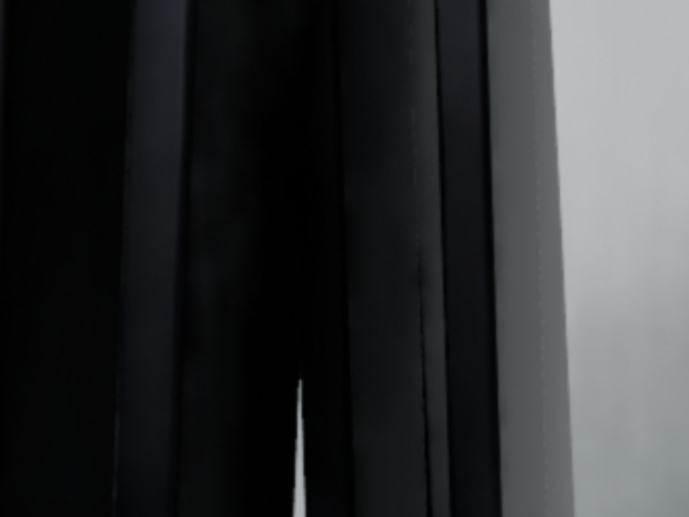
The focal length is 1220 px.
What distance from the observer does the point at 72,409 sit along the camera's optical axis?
9.2 cm

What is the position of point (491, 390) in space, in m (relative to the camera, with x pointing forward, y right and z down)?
(0.100, 0.012, 0.011)

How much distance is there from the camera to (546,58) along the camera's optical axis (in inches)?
5.46

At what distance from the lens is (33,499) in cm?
8.8

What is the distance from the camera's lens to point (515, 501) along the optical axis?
0.352 ft

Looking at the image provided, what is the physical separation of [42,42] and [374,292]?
0.129 ft

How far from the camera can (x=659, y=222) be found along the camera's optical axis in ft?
1.002

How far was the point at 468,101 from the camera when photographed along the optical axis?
98 mm

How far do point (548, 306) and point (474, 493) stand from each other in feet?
0.121

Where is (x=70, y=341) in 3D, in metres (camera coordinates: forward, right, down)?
(0.091, -0.020, 0.006)

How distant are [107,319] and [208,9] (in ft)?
0.095

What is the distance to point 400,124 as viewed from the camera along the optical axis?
11.9cm

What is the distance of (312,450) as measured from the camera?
104 mm

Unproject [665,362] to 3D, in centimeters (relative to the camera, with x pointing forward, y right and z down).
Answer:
(30.9, 8.2, 2.6)

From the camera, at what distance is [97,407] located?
0.096 metres

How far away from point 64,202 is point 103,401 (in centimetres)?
1.7
